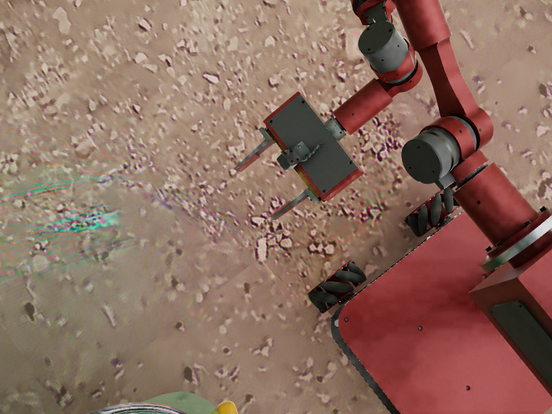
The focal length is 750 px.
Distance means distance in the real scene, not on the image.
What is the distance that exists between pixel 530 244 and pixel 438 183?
0.600ft

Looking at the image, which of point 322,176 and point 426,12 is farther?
point 426,12

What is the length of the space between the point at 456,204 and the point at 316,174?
1197 millimetres

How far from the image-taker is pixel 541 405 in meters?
1.960

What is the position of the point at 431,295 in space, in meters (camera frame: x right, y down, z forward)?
(0.418, 0.239, 2.008)

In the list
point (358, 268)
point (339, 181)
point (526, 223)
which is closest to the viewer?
point (339, 181)

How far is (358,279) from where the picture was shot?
2.180 metres

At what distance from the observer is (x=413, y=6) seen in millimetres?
1289

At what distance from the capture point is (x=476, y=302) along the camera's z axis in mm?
1439

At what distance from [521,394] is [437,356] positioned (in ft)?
0.790

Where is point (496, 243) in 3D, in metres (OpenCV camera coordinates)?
(0.379, 0.063, 1.289)

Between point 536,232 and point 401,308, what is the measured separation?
32.36 inches

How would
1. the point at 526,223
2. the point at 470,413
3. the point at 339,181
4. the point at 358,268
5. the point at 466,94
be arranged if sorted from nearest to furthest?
the point at 339,181 < the point at 526,223 < the point at 466,94 < the point at 470,413 < the point at 358,268

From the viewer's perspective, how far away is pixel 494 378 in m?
1.970

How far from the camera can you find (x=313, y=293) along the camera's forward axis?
2192 millimetres

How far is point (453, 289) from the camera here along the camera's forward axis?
201.4 centimetres

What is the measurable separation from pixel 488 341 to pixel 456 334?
86 millimetres

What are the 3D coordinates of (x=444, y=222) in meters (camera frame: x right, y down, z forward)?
(0.509, 0.046, 2.263)

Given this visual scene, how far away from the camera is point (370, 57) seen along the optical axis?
3.546ft

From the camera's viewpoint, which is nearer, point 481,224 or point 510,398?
point 481,224

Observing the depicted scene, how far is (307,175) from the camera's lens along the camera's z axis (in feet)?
3.811

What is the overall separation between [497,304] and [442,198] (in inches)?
40.11

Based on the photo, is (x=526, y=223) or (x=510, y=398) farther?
(x=510, y=398)
